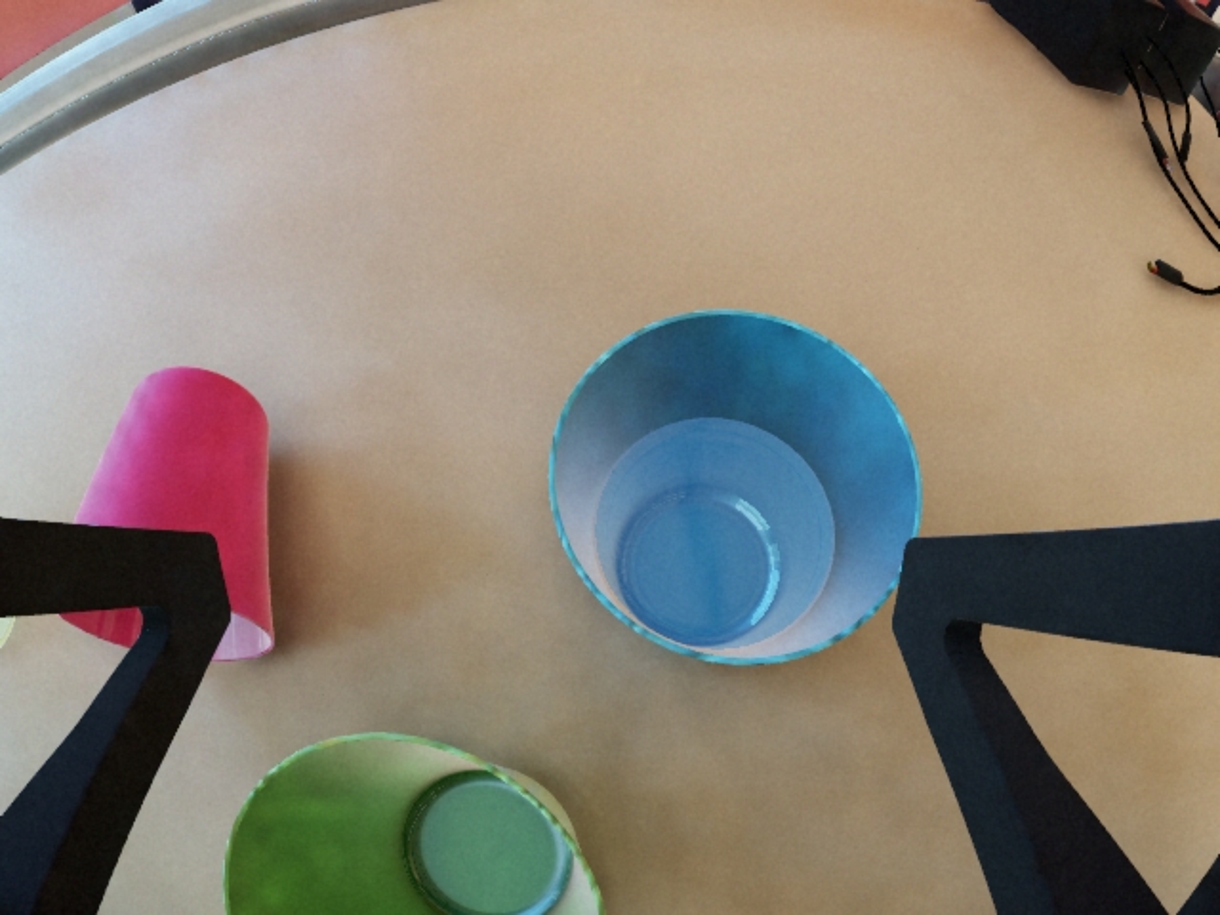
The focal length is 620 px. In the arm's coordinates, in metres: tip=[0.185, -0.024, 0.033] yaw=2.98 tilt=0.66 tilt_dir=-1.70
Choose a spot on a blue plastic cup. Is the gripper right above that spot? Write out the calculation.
Blue plastic cup: pixel (799, 473)
Where the gripper would land: (590, 665)
Offset right in the image ≈ 0.059 m
Offset up in the image ≈ 0.047 m
Image right, in the arm's axes = (cos(yaw), sin(yaw)) = (cos(2.98), sin(2.98)) = (-0.987, 0.161)
Image up, in the arm's axes = (-sin(yaw), cos(yaw)) = (-0.161, -0.987)
Move = offset right × image right + offset up × image up = 0.059 × (-0.987, 0.161) + 0.047 × (-0.161, -0.987) = (-0.066, -0.037) m
Goal = tip + move = (0.185, -0.024) + (-0.066, -0.037) = (0.119, -0.061) m
Distance to move = √((-0.066)² + (-0.037)²) = 0.076 m
Lined up (within 0.02 m)? 0.076 ≥ 0.02, so no
